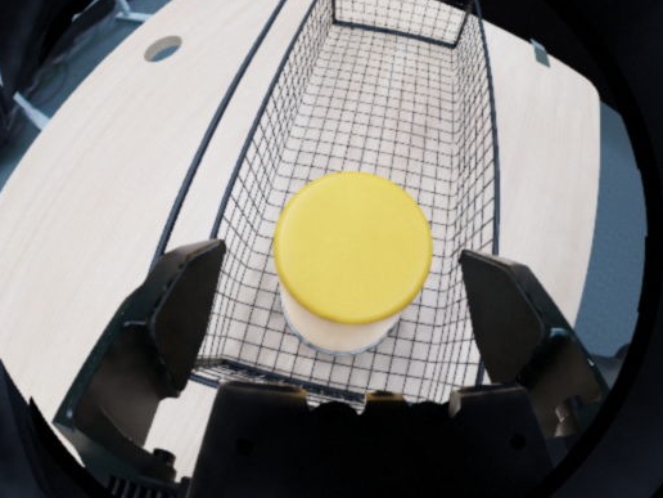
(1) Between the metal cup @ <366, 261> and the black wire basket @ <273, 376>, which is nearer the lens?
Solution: The metal cup.
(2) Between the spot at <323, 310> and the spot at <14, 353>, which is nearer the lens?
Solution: The spot at <323, 310>.
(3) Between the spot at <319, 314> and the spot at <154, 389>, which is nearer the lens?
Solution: The spot at <154, 389>.
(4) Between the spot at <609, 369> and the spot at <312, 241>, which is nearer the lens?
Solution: The spot at <312, 241>.
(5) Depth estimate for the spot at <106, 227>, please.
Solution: 24.5cm.
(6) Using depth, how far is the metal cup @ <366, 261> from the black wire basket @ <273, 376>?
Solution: 13.5cm.
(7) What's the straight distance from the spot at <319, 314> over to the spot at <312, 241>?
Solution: 2.6cm.
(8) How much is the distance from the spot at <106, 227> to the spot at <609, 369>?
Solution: 45.8cm.
